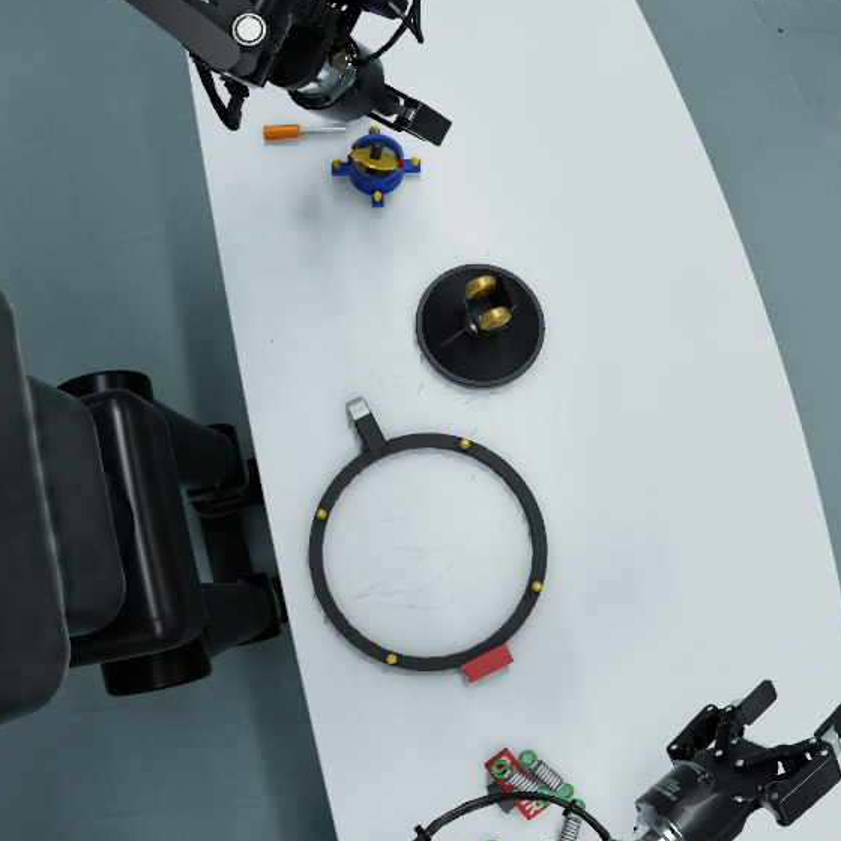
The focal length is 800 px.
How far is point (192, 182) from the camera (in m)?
1.682
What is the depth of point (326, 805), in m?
1.411
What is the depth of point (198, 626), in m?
0.792
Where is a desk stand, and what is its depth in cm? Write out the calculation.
Pixel: (466, 305)
Edge pixels: (421, 297), (537, 355)
Apparent span = √((537 - 421)² + (355 - 297)²) = 130 px
Physical span ≈ 13.1 cm
Depth = focal length × physical span / apparent span = 800 × 13.1 / 130 = 80.6 cm
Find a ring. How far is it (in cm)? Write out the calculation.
Pixel: (475, 660)
Edge pixels: (315, 514), (545, 578)
Apparent span = √((545 - 315)² + (578 - 514)²) = 239 px
Physical span ≈ 22.8 cm
Depth = focal length × physical span / apparent span = 800 × 22.8 / 239 = 76.3 cm
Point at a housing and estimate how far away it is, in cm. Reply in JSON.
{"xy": [386, 180], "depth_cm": 81.4}
